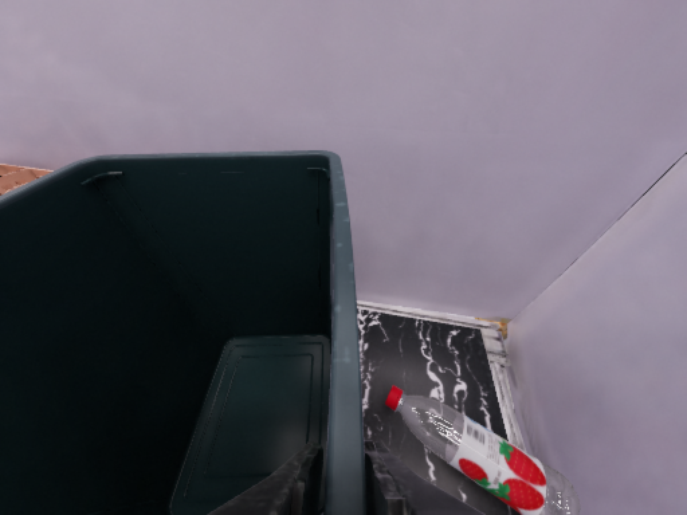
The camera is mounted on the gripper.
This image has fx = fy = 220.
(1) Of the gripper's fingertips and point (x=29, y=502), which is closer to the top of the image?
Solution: The gripper's fingertips.
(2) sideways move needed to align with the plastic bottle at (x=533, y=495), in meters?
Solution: right 0.219
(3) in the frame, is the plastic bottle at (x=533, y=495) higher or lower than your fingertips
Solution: Lower.
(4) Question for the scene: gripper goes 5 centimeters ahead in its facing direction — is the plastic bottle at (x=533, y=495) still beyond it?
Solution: Yes.
